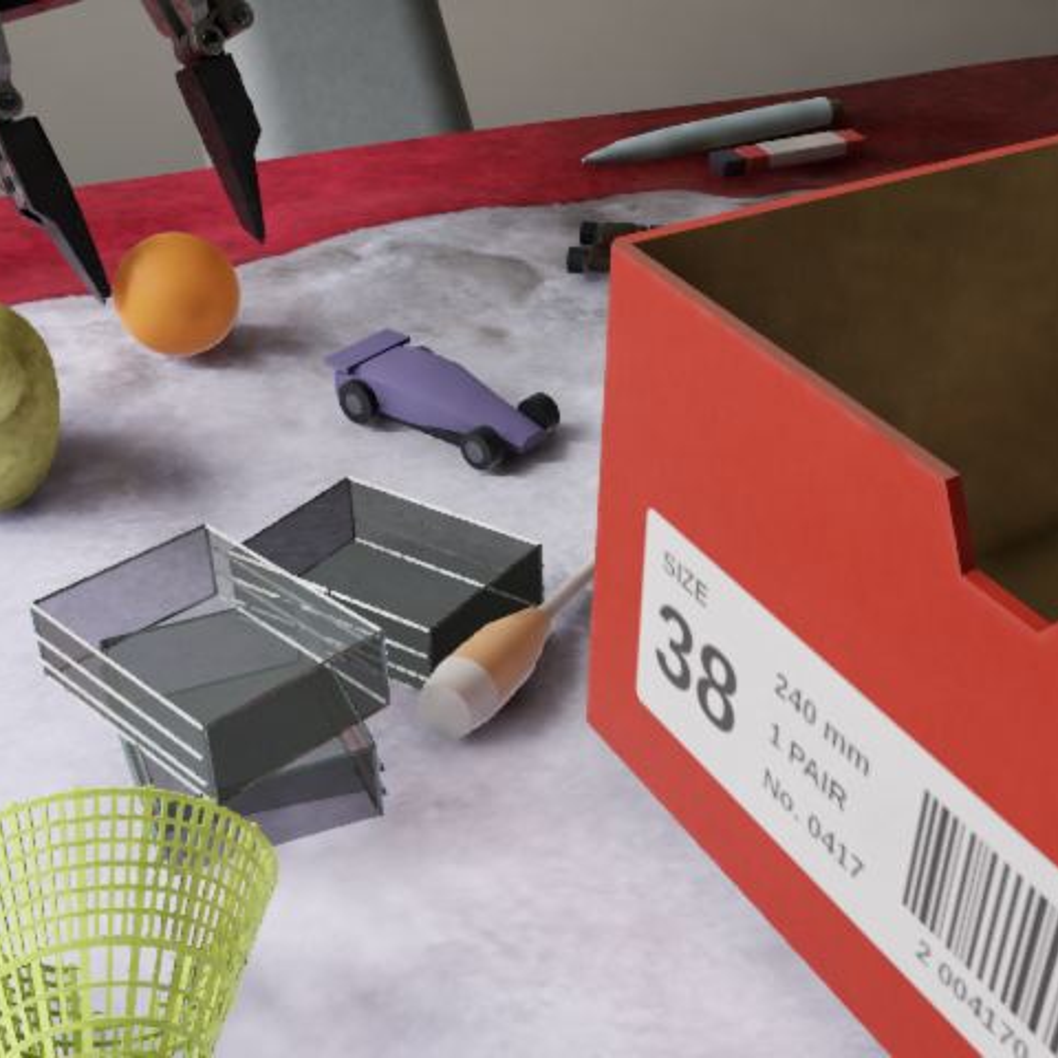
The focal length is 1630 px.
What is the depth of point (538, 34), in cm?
203.0
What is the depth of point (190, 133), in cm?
195.1
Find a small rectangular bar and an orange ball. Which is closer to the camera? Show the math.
Small rectangular bar: at (821, 150), depth ≈ 70.5 cm
Orange ball: at (166, 281), depth ≈ 51.2 cm
Compare the depths: 51.2 < 70.5
Closer to the camera: orange ball
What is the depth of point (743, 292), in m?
0.309
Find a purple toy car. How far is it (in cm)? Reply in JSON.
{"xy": [430, 408], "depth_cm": 48.4}
